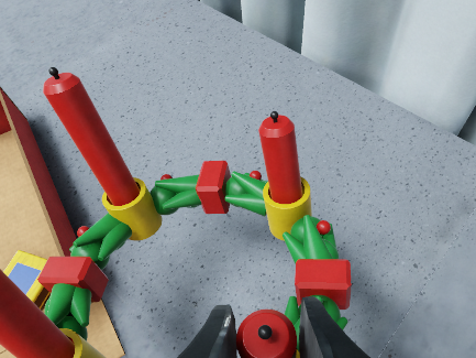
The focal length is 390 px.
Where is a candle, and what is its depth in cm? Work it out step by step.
Position in the image: (254, 337)
Edge pixels: (238, 353), (296, 353)
Apparent span = 296 − 238 = 58 px
True span ≈ 1.5 cm
Distance = focal length × true span / apparent span = 390 × 1.5 / 58 = 10.1 cm
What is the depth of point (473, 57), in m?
0.286
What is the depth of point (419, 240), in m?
0.294
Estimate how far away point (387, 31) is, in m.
0.367
